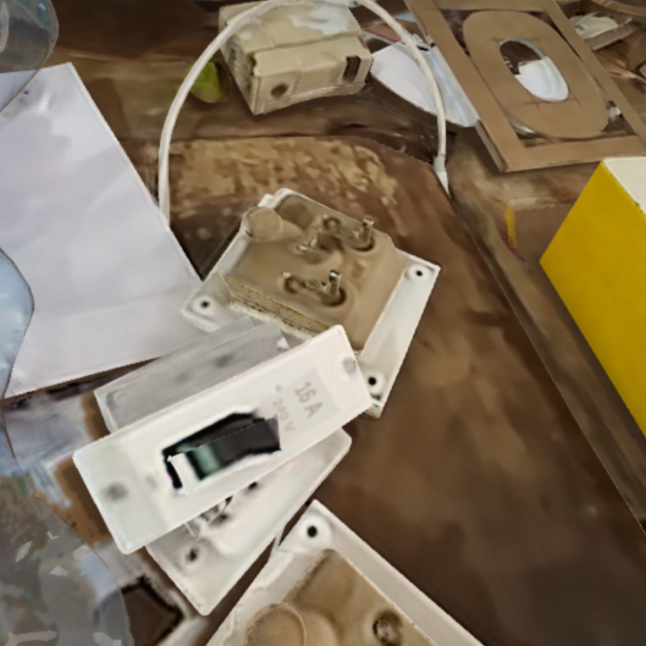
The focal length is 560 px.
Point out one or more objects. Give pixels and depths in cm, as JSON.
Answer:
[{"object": "flat brown oval ring", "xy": [544, 119], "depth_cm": 29.1}, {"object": "white switch", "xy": [209, 440], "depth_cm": 12.3}]

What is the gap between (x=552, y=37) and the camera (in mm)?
326

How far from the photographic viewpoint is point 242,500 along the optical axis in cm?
14.6

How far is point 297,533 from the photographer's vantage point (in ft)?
0.476

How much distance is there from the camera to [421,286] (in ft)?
0.661

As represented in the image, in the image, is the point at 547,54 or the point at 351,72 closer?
the point at 351,72

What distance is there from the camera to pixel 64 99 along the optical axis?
24.1 centimetres

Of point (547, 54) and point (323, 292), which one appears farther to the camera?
point (547, 54)

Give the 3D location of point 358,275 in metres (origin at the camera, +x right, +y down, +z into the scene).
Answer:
(0.011, -0.015, 0.178)

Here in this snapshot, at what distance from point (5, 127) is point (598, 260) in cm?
23.9

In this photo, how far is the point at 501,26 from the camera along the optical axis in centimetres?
31.9

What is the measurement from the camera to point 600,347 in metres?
0.212

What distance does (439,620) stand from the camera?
5.40 inches

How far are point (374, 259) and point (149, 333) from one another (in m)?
0.076

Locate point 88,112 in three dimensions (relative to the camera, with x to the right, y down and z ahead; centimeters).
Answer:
(-9.9, -8.9, 23.9)

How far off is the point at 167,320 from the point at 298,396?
0.068m

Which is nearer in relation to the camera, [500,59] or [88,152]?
[88,152]
